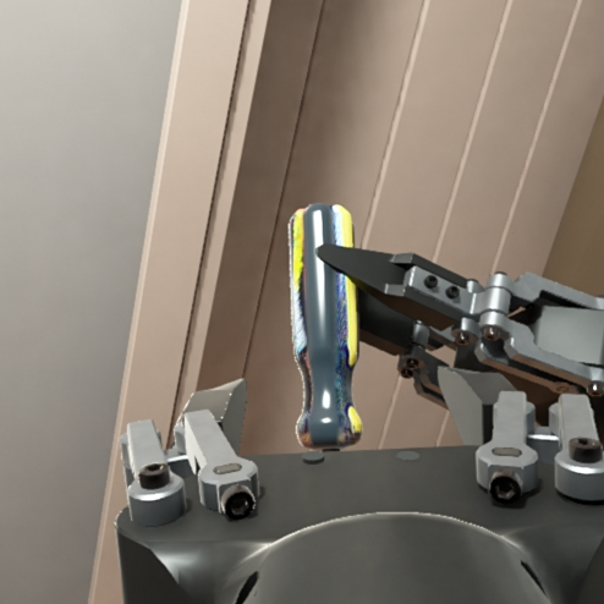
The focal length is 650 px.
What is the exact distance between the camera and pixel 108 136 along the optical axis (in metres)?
0.315

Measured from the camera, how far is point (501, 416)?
0.137 meters

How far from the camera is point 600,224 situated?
2.165 feet

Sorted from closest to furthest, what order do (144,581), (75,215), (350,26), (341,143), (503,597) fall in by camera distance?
(503,597) → (144,581) → (75,215) → (350,26) → (341,143)

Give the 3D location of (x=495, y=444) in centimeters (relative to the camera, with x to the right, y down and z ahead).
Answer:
(3.7, 2.7, 12.3)

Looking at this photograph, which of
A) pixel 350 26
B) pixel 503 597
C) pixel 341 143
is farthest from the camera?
pixel 341 143

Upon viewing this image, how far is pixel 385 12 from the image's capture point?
0.476 m

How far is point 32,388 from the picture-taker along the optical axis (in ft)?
1.113

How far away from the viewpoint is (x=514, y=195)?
0.635m

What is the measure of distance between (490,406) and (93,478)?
28.4 cm

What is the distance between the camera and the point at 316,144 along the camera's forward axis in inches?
19.03

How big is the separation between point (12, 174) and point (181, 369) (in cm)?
14.7

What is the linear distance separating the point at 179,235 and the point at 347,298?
13.5cm

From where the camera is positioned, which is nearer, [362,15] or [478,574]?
[478,574]

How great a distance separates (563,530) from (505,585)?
3.3 centimetres

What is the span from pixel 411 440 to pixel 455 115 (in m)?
0.335

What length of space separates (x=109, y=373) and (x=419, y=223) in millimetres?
321

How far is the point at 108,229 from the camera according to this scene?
332mm

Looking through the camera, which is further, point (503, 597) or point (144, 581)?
point (144, 581)

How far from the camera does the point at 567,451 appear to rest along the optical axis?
0.116 m

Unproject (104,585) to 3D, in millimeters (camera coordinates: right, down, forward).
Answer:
(-124, 178, 406)

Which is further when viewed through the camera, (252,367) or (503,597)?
(252,367)

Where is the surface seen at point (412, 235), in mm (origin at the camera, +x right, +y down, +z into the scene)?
(99, -59, 575)
